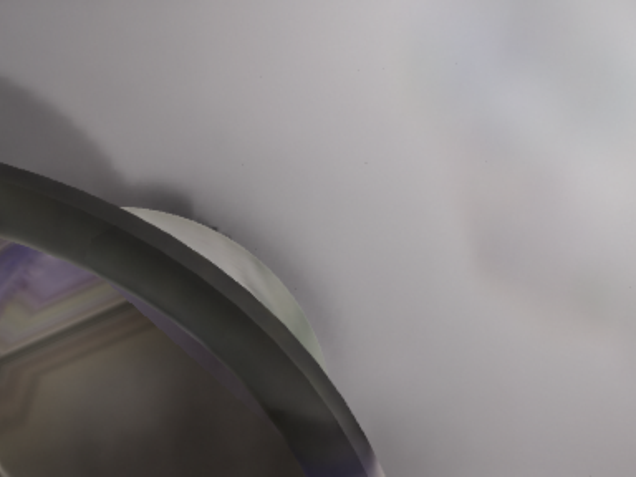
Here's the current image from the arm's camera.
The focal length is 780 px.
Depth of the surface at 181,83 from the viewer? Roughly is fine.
7 in
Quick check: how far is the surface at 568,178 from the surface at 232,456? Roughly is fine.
4 in
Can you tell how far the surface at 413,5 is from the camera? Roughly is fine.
6 in
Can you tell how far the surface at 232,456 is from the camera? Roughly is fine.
7 in
